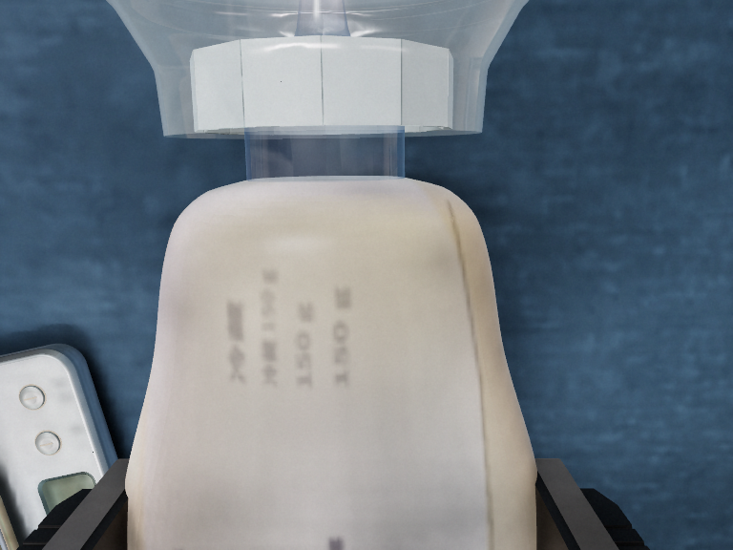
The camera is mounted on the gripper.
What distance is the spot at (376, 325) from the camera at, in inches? 3.0 in or so.
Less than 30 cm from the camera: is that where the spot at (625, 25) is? Yes
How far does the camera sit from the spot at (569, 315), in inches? 6.0 in from the camera.
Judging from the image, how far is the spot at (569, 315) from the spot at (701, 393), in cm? About 4.1 cm.
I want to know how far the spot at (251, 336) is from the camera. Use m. The depth is 0.078 m.
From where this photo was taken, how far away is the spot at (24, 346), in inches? The camera is 6.2 in from the spot at (24, 346).
